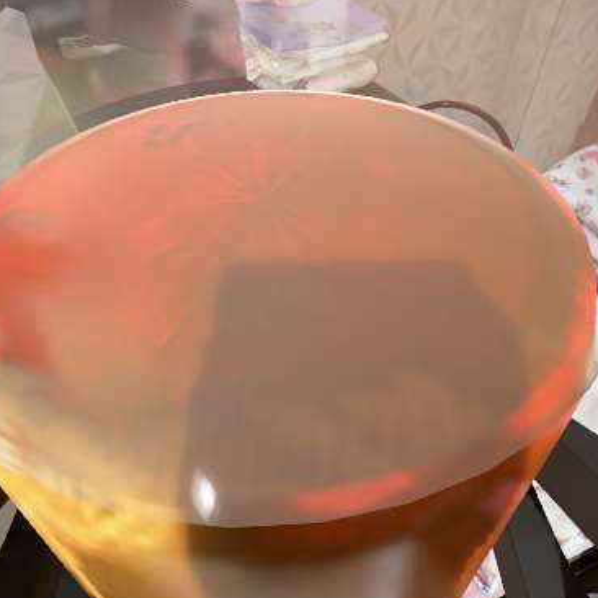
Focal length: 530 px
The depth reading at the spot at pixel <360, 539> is 4.3 cm.
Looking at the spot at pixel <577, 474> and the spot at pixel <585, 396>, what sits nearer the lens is the spot at pixel <577, 474>.
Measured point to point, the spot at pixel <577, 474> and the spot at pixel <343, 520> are 4.6 cm apart.
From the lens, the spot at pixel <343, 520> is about 4.2 cm away.
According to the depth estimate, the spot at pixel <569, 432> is 7.9 cm from the camera.
